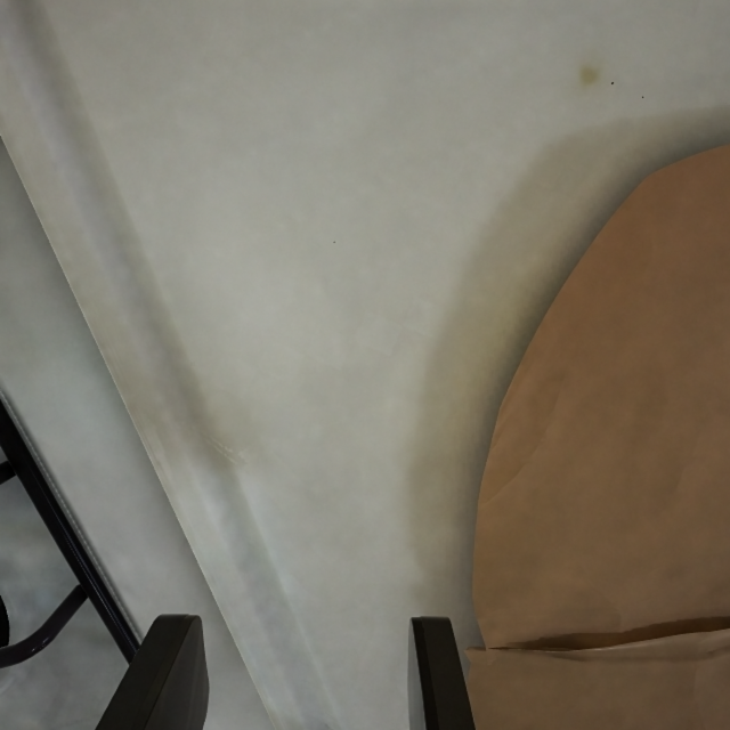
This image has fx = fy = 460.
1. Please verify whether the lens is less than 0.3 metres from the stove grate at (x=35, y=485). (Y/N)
Y
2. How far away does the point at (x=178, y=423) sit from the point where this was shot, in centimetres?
The point at (x=178, y=423) sits about 12.2 centimetres away.
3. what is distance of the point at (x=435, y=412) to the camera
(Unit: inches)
I'd estimate 4.8 inches.
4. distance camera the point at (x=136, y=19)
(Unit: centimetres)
It's 9.7 centimetres away.
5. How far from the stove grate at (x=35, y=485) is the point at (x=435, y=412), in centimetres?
Around 14.9 centimetres.
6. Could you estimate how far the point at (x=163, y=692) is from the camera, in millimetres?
Looks like 65 millimetres.
